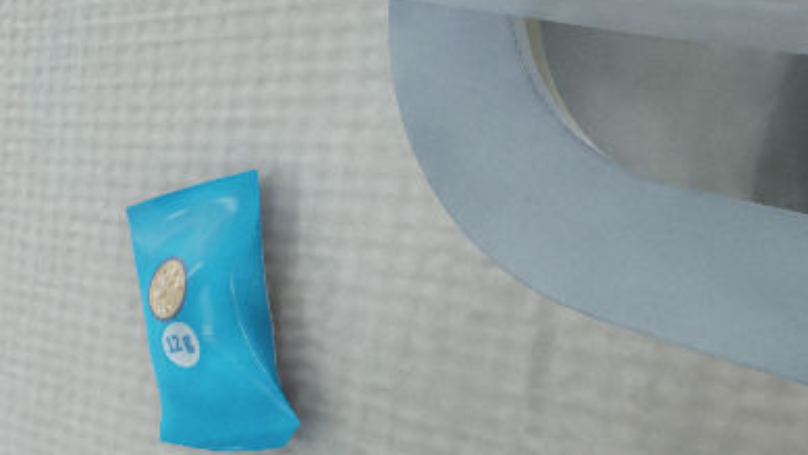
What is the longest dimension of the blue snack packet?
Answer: 0.099 metres.
